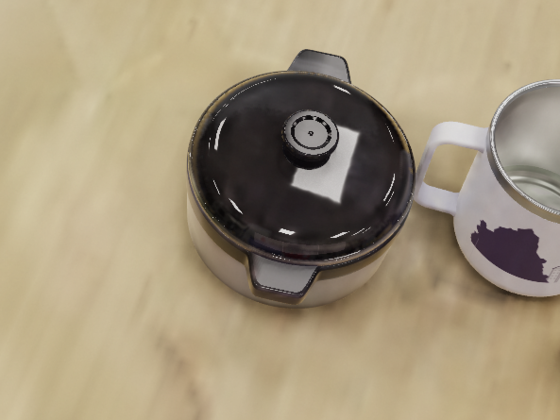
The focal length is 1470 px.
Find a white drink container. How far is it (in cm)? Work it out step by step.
Location: (537, 163)
Edges: (504, 99), (504, 289)
Size in the image = 289 - 99 = 190 px
True size ≈ 11.0 cm
Distance = focal length * true size / size in the image = 1470 * 11.0 / 190 = 85.1 cm
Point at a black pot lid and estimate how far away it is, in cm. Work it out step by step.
Location: (333, 193)
Edges: (187, 168), (415, 168)
Size in the image = 415 - 187 = 228 px
True size ≈ 12.3 cm
Distance = focal length * true size / size in the image = 1470 * 12.3 / 228 = 79.3 cm
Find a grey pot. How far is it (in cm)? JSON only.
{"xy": [325, 287], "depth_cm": 79.3}
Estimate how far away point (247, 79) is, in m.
0.82
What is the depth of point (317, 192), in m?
0.77
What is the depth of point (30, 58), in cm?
88.6
